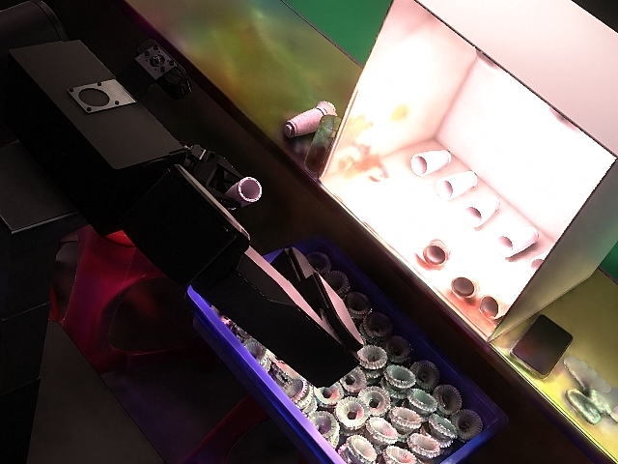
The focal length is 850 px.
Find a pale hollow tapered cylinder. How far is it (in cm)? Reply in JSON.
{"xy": [504, 244], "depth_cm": 176.7}
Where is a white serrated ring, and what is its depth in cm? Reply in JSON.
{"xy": [349, 423], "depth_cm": 160.1}
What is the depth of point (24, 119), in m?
1.152
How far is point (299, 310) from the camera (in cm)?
118.5
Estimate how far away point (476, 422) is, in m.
1.704
